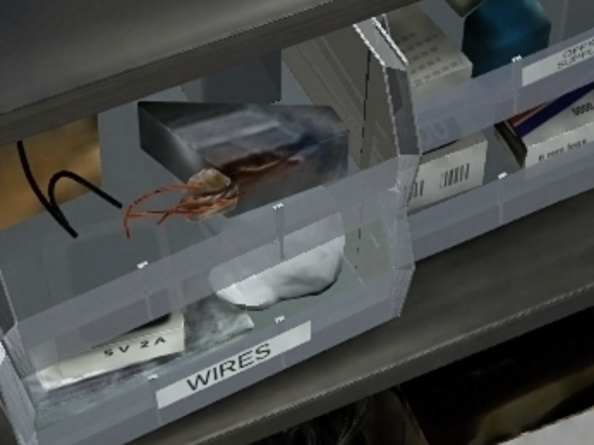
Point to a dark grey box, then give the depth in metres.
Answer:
[251,145], 1.430 metres

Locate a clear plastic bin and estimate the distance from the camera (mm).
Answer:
(484, 103), 1473 mm

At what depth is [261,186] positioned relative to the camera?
1.44 metres

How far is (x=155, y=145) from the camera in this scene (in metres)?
1.47

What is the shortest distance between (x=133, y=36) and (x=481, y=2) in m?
0.38

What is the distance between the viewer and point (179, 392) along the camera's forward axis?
147.5cm

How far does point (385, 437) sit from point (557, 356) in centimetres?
15.4

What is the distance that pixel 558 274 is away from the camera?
158.0 centimetres

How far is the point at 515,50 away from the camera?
1.50 metres

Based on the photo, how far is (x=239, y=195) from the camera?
4.587 feet

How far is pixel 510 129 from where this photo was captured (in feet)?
5.28

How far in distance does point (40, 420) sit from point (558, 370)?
1.867 feet

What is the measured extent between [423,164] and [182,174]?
19.3cm

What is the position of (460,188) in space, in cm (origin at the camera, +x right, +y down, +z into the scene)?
(11.4, -2.4, 161.2)

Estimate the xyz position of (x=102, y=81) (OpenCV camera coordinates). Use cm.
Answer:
(-9.9, -7.2, 117.9)

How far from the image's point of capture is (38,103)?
1171 millimetres
